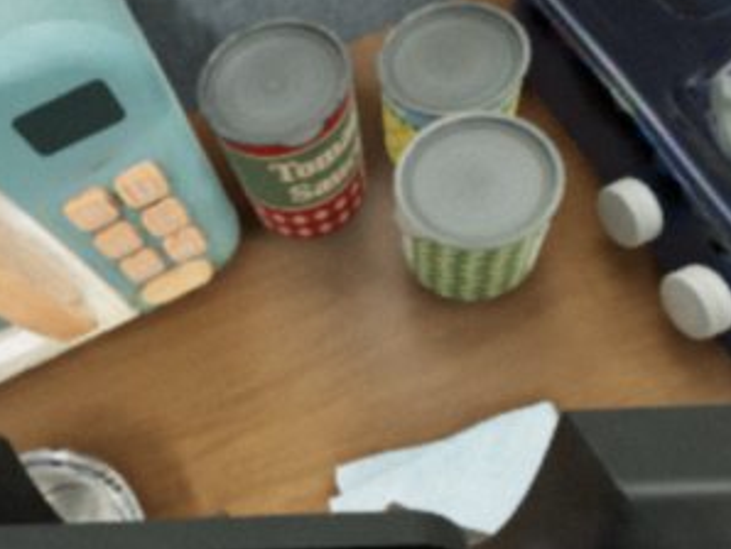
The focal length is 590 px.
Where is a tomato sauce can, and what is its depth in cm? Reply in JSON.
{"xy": [288, 91], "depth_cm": 23.4}
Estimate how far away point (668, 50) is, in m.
0.243
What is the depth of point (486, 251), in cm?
21.9
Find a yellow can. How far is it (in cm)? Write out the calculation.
Location: (457, 77)
Endpoints: (382, 98), (527, 35)
Size in the image = sqrt((527 - 382)^2 + (98 - 35)^2) = 158 px
True size: about 6.5 cm
Distance from the camera = focal length * true size / size in the image = 590 * 6.5 / 158 = 24.3 cm
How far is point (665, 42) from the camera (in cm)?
24.5
